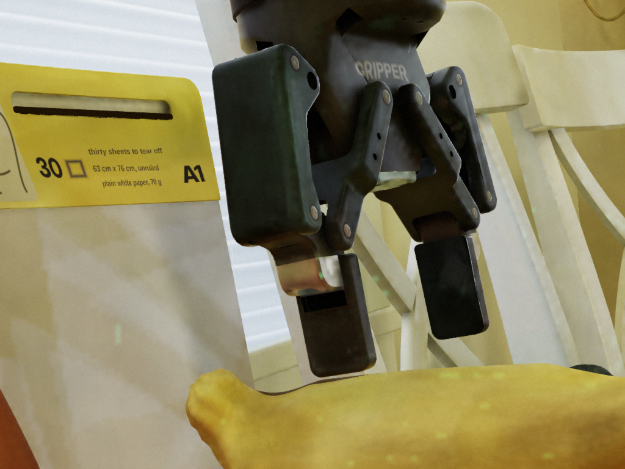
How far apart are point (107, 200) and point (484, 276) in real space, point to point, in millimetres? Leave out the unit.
933

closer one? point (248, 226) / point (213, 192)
point (248, 226)

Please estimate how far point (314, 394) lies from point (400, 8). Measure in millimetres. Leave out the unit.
140

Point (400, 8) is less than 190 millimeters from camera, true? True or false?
False

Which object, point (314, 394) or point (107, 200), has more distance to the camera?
point (107, 200)

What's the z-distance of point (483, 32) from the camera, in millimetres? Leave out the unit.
1053

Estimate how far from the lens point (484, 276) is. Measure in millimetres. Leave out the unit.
1652

